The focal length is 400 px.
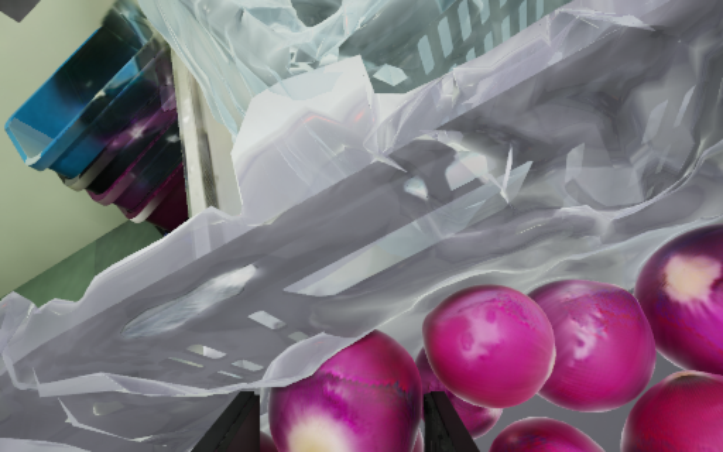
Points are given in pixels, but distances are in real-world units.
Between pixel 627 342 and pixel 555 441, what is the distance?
6.2 centimetres

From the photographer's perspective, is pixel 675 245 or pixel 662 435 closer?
pixel 662 435

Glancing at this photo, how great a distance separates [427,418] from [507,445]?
0.074 m

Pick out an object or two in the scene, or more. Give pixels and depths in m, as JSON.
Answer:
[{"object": "plastic crate", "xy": [171, 311], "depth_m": 0.149}]

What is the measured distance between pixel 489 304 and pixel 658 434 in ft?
0.314

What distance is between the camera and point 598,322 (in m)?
0.207

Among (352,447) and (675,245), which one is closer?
(352,447)

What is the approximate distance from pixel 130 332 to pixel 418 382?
12.2 centimetres

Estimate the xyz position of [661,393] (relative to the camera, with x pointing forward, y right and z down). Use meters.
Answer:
(0.192, 0.146, 0.081)

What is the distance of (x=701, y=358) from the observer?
20.1cm

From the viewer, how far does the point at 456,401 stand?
22.6 centimetres

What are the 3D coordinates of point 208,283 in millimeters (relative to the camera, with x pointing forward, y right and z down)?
(148, -57, 21)

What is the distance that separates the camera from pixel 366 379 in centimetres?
16.6

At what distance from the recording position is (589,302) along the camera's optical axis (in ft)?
0.705

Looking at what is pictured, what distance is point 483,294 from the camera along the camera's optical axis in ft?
0.640

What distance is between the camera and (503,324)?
18.2 cm

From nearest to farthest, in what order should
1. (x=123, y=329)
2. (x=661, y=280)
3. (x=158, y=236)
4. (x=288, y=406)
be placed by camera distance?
(x=123, y=329)
(x=288, y=406)
(x=661, y=280)
(x=158, y=236)

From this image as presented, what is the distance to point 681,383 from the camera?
18.8 centimetres
